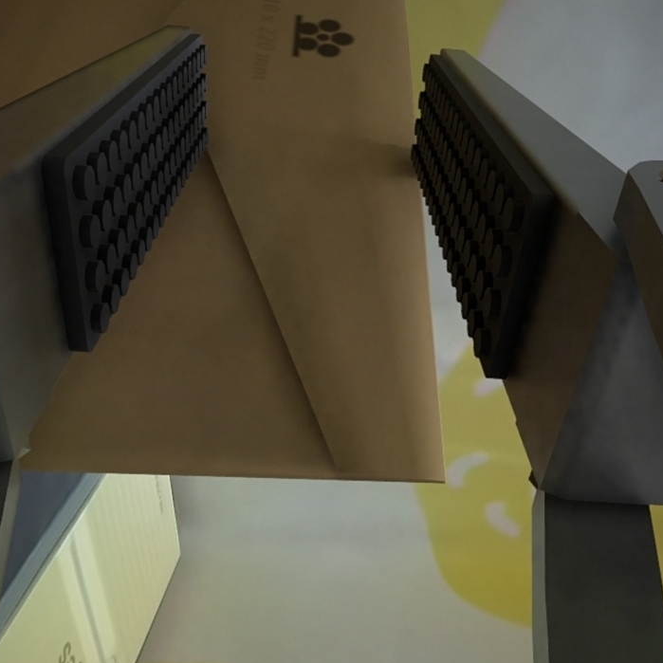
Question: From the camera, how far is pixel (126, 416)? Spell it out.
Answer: Ten centimetres

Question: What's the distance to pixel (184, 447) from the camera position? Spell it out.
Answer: Nine centimetres

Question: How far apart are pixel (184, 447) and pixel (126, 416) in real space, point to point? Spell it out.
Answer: One centimetre

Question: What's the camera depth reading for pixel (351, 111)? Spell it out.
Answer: Fourteen centimetres

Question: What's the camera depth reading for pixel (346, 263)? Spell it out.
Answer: Eleven centimetres

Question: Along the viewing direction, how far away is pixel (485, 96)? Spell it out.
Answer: Nine centimetres

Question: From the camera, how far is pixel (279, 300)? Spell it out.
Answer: Eleven centimetres

